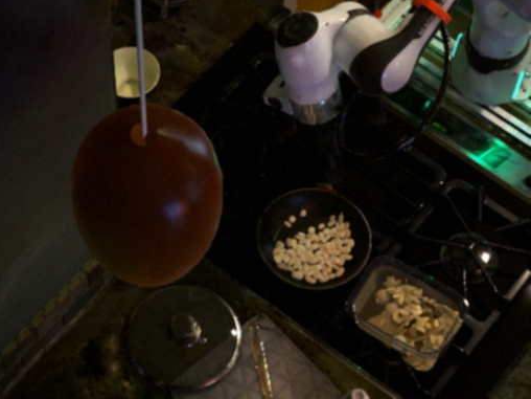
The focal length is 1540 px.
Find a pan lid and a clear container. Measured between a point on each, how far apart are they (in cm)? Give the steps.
Pan lid: pixel (197, 329), depth ≈ 248.8 cm
Clear container: pixel (369, 283), depth ≈ 265.1 cm
Gap in the image plane ≈ 30.4 cm
Depth gap = 265.1 - 248.8 = 16.3 cm
Distance = sqrt(gap in the image plane^2 + depth gap^2) = sqrt(30.4^2 + 16.3^2) = 34.5 cm
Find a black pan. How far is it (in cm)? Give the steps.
Location: (315, 201)
Edge pixels: (283, 194), (343, 283)
Size in the image = sqrt((343 - 283)^2 + (283 - 194)^2) = 107 px
True size ≈ 19.4 cm
Distance = focal length * true size / size in the image = 1540 * 19.4 / 107 = 279.2 cm
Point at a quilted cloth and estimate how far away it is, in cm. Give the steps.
Location: (295, 364)
Edge pixels: (269, 384), (302, 353)
Size in the image = sqrt((302 - 269)^2 + (384 - 353)^2) = 45 px
True size ≈ 7.6 cm
Distance = focal length * true size / size in the image = 1540 * 7.6 / 45 = 260.1 cm
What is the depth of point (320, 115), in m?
2.46
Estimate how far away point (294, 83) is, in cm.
241.9
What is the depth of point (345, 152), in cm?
238.3
